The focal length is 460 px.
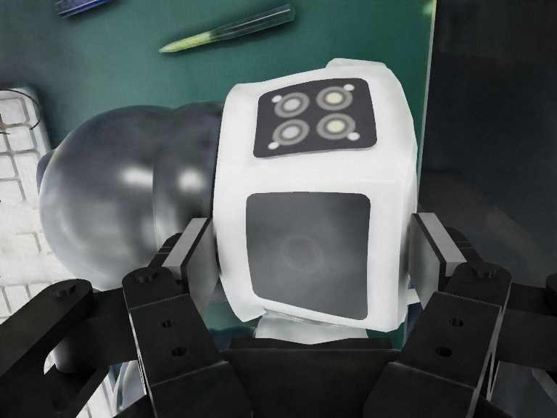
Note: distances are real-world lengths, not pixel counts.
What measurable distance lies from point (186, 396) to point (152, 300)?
0.137 ft

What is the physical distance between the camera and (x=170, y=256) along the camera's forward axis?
0.125 meters

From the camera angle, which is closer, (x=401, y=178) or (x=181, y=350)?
(x=181, y=350)

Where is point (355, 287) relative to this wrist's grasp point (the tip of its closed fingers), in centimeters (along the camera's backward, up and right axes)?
(1.3, -1.3, 1.2)

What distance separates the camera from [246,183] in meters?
0.145

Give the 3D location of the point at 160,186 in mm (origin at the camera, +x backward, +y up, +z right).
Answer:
(-157, 8, -40)

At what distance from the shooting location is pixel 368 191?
0.432 ft

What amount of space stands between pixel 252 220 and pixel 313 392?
0.078 m

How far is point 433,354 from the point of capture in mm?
73

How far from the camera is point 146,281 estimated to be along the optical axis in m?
0.110

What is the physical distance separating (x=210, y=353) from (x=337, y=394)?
2.2 cm

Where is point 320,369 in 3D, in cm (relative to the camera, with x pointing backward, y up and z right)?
(-8.0, -2.8, 0.7)

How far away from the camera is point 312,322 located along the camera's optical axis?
17.3 cm

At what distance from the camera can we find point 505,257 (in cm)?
66.9

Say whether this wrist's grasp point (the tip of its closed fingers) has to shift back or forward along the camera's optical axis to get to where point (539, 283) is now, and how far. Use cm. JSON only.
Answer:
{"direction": "forward", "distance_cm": 44.3}

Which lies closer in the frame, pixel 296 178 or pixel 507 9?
pixel 296 178

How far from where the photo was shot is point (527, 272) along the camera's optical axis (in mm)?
625

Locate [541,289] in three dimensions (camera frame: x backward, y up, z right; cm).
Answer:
(-10.7, -1.9, 6.2)

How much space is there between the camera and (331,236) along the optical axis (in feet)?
0.454

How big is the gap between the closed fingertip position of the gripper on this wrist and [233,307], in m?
0.039

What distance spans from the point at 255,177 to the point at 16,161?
251 millimetres

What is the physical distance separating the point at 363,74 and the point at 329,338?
0.141 metres

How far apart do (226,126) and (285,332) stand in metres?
0.139

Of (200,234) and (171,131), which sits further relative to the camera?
(171,131)

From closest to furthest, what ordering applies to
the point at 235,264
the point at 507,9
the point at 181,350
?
the point at 181,350 → the point at 235,264 → the point at 507,9

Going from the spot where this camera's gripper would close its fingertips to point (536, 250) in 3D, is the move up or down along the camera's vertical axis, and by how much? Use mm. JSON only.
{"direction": "down", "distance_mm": 51}

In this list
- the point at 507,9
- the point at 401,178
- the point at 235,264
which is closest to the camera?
the point at 401,178
